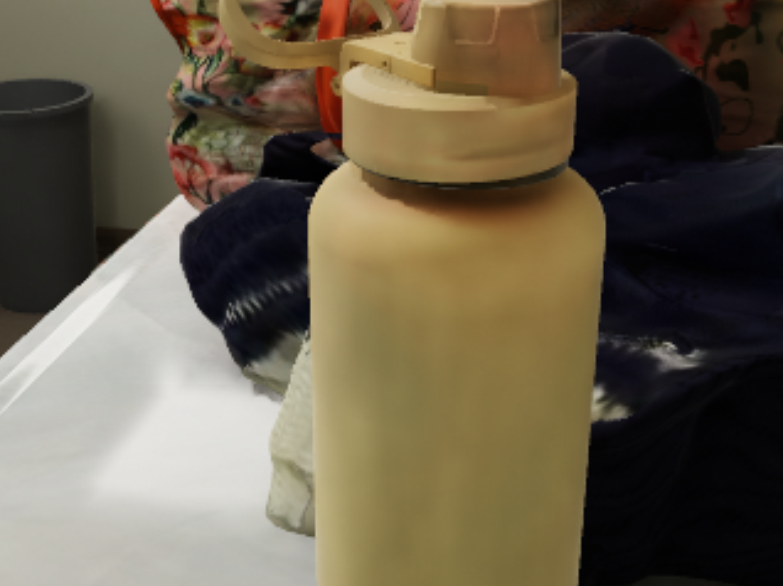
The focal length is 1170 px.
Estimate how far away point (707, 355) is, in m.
0.442
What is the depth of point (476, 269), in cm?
31.5
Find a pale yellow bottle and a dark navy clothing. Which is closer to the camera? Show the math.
Pale yellow bottle: at (437, 345), depth: about 32.4 cm
Dark navy clothing: at (690, 409), depth: about 43.2 cm
Compare the depths: 32.4 < 43.2
Closer: pale yellow bottle
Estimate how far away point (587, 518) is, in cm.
46.7
